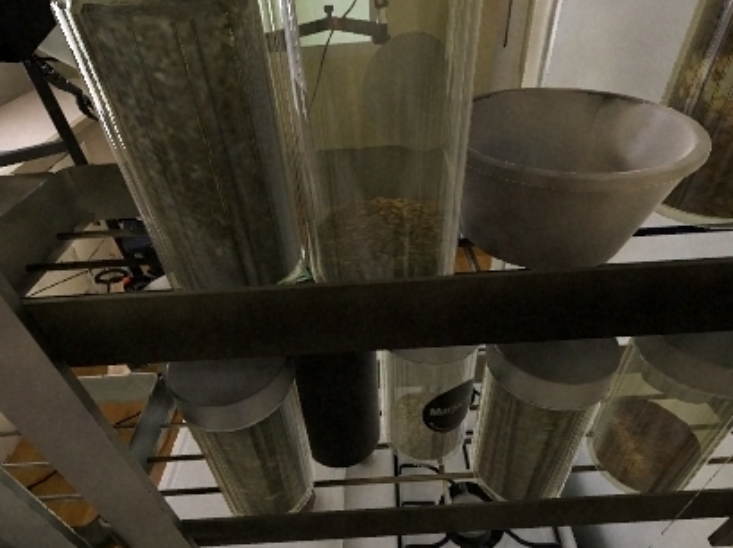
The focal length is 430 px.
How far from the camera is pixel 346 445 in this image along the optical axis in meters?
0.20

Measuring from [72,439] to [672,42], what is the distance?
58.1 cm

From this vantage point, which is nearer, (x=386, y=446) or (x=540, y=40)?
(x=386, y=446)

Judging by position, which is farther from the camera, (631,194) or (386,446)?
(386,446)

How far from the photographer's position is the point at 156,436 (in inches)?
9.32

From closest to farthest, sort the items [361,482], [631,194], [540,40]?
1. [631,194]
2. [361,482]
3. [540,40]

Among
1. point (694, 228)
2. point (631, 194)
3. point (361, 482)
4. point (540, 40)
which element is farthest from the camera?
point (540, 40)

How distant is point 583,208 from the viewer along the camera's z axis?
109 mm

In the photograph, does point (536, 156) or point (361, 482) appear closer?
point (536, 156)

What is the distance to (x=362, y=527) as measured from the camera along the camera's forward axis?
0.19 metres

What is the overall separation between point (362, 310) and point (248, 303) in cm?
2.9

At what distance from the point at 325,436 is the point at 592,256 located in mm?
137

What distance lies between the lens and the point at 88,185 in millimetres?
176

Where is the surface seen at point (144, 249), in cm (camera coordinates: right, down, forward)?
(-55.7, -6.0, 107.2)

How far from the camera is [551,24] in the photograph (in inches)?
28.11

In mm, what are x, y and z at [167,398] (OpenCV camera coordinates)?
(-117, 74, 252)

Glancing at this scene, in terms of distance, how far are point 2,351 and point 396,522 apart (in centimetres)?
16.0

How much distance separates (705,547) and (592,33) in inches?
24.32

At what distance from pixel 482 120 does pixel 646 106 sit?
50 mm

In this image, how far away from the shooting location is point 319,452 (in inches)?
8.22

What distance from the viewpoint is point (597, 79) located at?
0.58 metres

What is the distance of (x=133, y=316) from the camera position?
10.9 cm

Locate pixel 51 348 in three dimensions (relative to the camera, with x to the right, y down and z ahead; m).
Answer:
(-0.083, 0.020, 0.113)
